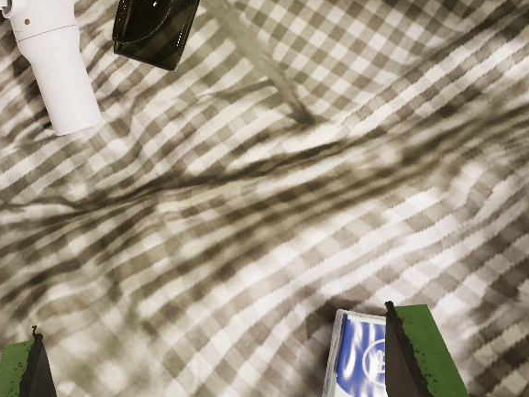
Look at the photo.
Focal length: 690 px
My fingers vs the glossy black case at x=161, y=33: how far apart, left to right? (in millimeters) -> left 25
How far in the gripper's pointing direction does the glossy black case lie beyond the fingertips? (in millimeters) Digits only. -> 338
